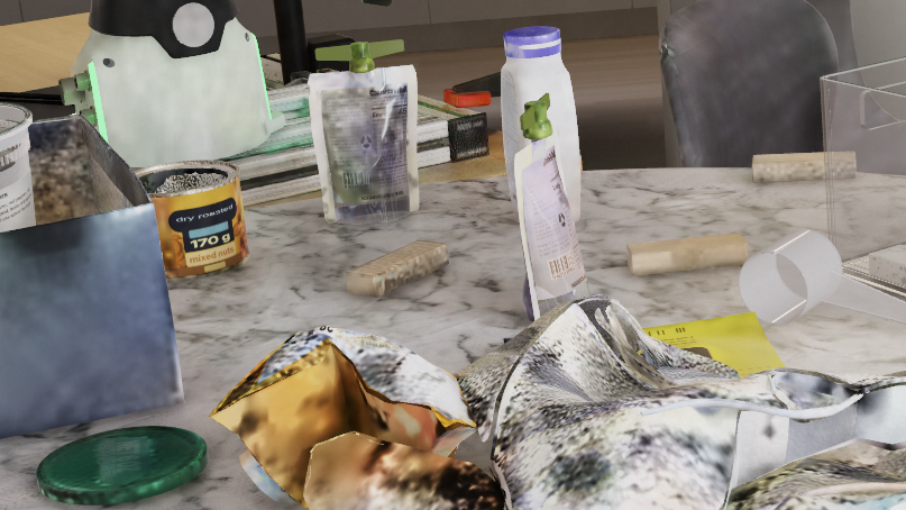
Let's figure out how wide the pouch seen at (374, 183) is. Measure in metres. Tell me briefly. About 0.074 m across.
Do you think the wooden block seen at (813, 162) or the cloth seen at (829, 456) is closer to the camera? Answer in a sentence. That would be the cloth.
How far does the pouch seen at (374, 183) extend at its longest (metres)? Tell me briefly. Probably 0.108 m.
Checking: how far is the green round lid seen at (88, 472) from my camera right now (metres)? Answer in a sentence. I'd estimate 1.018 m.
